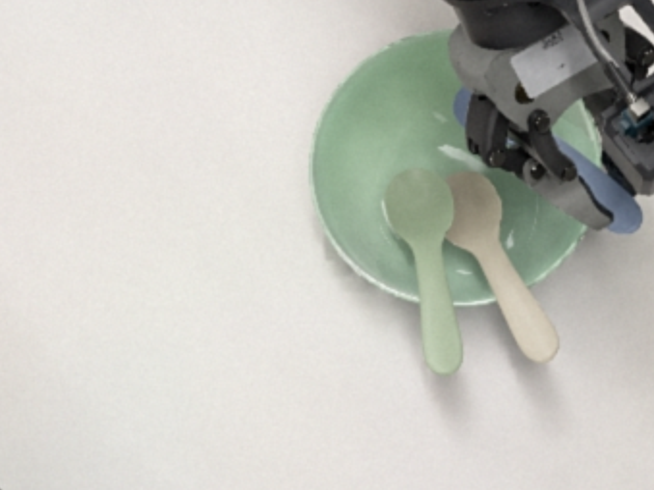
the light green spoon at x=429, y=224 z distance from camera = 1.23 metres
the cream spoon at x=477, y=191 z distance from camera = 1.24 metres
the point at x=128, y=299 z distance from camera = 1.25 metres
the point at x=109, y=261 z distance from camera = 1.26 metres
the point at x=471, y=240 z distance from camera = 1.21 metres
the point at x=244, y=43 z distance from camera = 1.29 metres
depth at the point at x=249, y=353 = 1.24 metres
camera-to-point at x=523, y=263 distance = 1.23 metres
